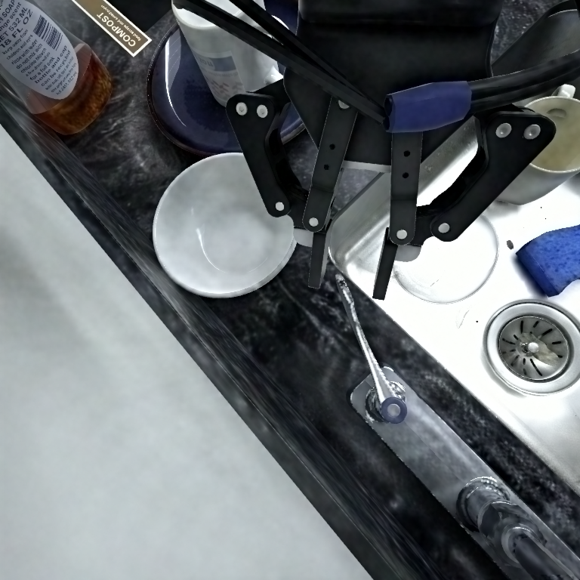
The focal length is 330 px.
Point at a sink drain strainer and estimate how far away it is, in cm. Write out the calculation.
Position in the image: (541, 330)
Edge pixels: (533, 316), (533, 379)
Apparent size = 379 − 316 = 63 px
Real size ≈ 8.1 cm
Depth = focal length × real size ÷ apparent size = 330 × 8.1 ÷ 63 = 42.4 cm
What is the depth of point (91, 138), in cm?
40.8
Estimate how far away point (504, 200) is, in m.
0.449
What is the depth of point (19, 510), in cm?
7.2
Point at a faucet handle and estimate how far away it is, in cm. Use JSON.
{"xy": [397, 409], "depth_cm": 23.4}
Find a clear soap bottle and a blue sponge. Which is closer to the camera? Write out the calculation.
Clear soap bottle: at (57, 69), depth ≈ 34.9 cm
Blue sponge: at (558, 248), depth ≈ 41.2 cm
Depths: 34.9 < 41.2
Answer: clear soap bottle
